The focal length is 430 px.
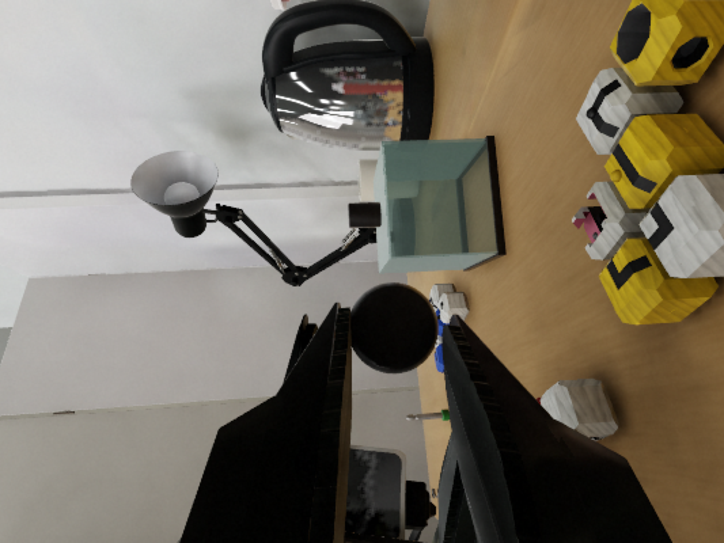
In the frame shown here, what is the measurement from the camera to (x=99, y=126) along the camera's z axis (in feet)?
2.560

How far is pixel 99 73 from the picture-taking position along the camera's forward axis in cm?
67.0

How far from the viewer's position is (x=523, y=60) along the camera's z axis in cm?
30.4

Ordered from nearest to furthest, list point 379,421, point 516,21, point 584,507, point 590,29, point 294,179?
point 584,507, point 590,29, point 516,21, point 294,179, point 379,421

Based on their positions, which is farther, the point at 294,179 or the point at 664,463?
the point at 294,179

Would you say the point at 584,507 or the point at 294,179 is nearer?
the point at 584,507

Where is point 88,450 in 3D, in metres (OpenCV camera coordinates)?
(-0.700, 0.458, 1.116)

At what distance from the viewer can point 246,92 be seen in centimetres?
72.4

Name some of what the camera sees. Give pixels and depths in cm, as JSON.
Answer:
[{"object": "yellow white blocks", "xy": [675, 201], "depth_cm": 13.6}, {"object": "black desk lamp", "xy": [160, 177], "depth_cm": 71.8}, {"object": "translucent case", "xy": [438, 204], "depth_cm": 35.7}]

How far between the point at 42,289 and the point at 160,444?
60.2 cm

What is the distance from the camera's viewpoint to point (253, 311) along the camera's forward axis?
1.274 m

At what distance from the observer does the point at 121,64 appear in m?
0.656

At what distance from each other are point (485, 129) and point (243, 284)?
105.3cm

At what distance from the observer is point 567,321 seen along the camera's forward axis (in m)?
0.263

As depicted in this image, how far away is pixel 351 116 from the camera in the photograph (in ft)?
1.909

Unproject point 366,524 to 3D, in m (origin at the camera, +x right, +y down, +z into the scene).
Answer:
(0.002, 0.111, 0.187)

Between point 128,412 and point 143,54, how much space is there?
2.940ft

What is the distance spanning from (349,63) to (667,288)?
0.520m
